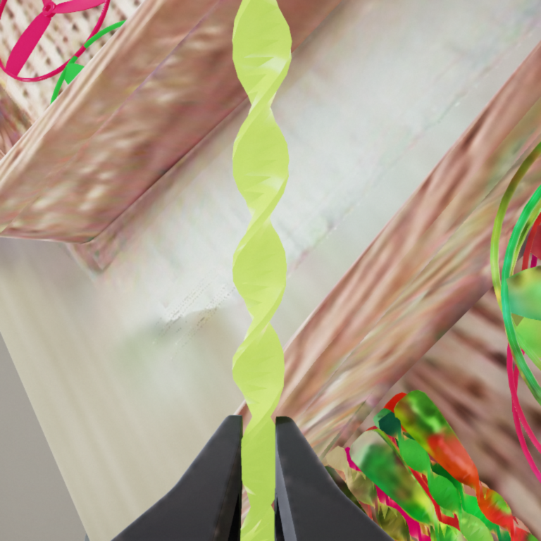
Determine whether the twisted stick at <372, 462> or the green plastic ring at <525, 289> is closer to the gripper's fingertip.
=> That would be the green plastic ring.
Horizontal and vertical move so the jaws point at the plastic ring at <532, 158>? Answer in mm.
=> Shift 101 millimeters right and 28 millimeters up.
What's the forward offset of the plastic ring at <532, 158> from the fingertips along the tool axis? Answer in mm.
=> Around 121 millimeters to go.
